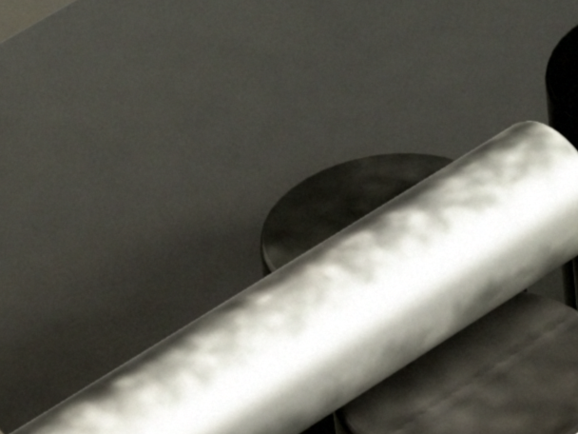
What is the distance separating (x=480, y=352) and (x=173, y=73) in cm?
18.0

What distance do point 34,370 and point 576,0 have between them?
0.463 ft

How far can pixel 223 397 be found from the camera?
555 millimetres

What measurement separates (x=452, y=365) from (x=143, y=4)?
20.6cm

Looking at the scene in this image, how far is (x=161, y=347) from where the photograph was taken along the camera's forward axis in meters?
0.561

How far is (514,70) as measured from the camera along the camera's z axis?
73.9 centimetres

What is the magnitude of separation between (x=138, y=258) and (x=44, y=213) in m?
0.024

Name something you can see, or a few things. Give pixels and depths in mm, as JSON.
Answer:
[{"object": "long steel bar", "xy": [311, 324], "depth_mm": 564}]

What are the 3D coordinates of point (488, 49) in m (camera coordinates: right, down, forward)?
(0.038, -0.032, 0.746)

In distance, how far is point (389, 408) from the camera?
577mm

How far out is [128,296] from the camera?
69.7 cm

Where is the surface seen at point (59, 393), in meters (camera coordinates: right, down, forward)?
(-0.040, 0.031, 0.677)

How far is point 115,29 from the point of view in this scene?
766 mm

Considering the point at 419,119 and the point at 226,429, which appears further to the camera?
the point at 419,119

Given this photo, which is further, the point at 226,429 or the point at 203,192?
the point at 203,192

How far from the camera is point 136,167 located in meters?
0.728

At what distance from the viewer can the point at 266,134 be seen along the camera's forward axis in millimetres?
732
